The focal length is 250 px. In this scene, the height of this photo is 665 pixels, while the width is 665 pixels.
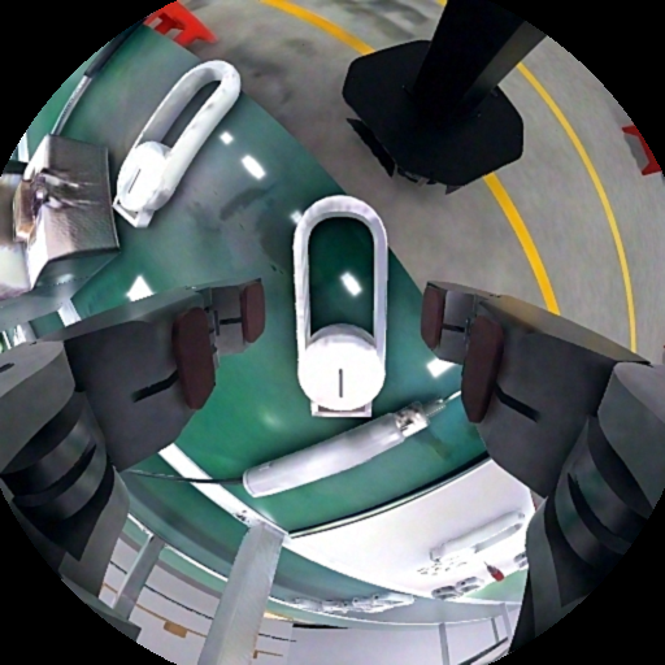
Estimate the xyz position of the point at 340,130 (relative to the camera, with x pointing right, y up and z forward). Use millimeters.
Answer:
(31, 752, 733)

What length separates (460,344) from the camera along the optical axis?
104 mm

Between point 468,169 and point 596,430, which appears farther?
point 468,169

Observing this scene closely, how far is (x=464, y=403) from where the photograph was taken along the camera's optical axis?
0.232ft

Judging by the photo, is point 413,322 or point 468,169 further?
point 468,169

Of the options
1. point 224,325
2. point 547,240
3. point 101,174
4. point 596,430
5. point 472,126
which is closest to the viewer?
point 596,430

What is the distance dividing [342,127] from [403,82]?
32.6cm

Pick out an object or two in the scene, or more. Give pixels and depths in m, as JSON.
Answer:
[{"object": "metal upright post", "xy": [264, 540], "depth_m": 0.253}, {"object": "dark screwdriver cord", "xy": [237, 479], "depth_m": 0.237}, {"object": "electric screwdriver", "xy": [391, 434], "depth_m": 0.182}]

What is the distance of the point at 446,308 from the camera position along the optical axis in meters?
0.105

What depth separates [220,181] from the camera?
15.7 centimetres

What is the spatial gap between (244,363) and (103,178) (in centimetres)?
23.9

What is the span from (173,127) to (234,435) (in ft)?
0.993

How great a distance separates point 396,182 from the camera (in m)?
0.785

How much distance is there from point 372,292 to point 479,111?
78.9 centimetres

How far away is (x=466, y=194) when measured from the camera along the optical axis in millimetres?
769

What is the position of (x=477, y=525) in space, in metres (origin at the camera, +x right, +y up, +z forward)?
(0.212, -0.283, 0.251)

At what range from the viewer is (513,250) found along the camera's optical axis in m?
0.812

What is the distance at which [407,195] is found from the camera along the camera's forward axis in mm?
797
